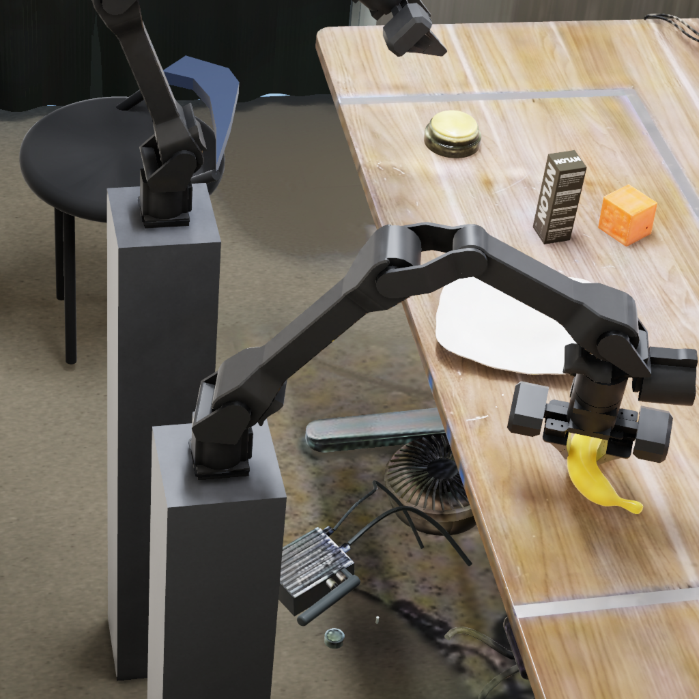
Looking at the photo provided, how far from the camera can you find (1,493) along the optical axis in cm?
346.8

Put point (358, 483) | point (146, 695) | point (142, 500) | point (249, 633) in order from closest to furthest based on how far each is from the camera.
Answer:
1. point (249, 633)
2. point (142, 500)
3. point (146, 695)
4. point (358, 483)

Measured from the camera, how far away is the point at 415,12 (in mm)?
2437

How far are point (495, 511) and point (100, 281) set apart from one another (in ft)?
6.150

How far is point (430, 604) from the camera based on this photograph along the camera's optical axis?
3.342 metres

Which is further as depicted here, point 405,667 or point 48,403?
point 48,403

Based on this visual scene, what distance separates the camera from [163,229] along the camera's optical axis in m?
2.627

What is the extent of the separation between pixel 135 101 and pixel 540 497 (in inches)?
64.26

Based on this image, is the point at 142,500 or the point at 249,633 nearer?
the point at 249,633

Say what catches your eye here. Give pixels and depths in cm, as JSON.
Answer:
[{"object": "black box", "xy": [558, 179], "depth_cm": 258.7}, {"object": "orange block", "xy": [621, 223], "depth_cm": 266.8}, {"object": "yellow banana", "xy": [581, 457], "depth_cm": 226.8}, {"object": "push button", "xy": [449, 132], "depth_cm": 279.8}]

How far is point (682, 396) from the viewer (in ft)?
6.994

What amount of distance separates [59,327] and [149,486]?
1025 millimetres

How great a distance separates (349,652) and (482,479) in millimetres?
1029

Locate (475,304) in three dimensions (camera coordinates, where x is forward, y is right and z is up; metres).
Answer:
(2.538, 0.167, 0.060)

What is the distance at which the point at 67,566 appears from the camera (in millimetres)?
3342

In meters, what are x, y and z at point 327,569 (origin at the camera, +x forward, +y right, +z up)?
(2.852, -0.033, -0.327)

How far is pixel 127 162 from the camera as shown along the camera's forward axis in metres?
3.524

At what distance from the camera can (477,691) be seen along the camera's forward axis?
10.497 feet
